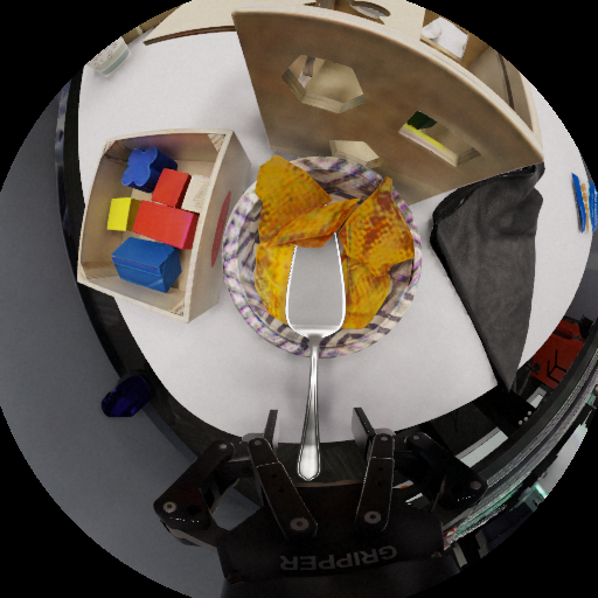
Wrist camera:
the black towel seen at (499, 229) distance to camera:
7 inches
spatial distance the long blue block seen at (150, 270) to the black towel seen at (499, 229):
14 inches
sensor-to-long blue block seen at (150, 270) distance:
6 inches
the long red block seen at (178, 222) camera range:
6 inches
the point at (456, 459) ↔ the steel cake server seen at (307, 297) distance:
6 inches
